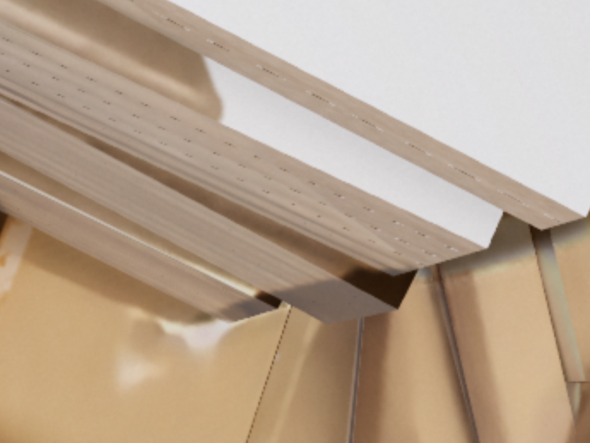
Between the wooden block @ (118, 189) and the spot at pixel (144, 117), the distance is 11.3cm.
The distance separating the spot at pixel (129, 139) and the spot at pixel (207, 317) is roughly 25.4cm.
The distance of the spot at pixel (325, 351) from the spot at pixel (301, 442) is about 3.2cm.
The vector from the spot at pixel (84, 361) to the spot at pixel (19, 2) has a length of 33.0cm.
From the lens, the wooden block @ (118, 189) is about 56.1cm away.
From the camera's viewpoint, the closer of the spot at pixel (301, 442) and the spot at pixel (144, 117) is the spot at pixel (144, 117).
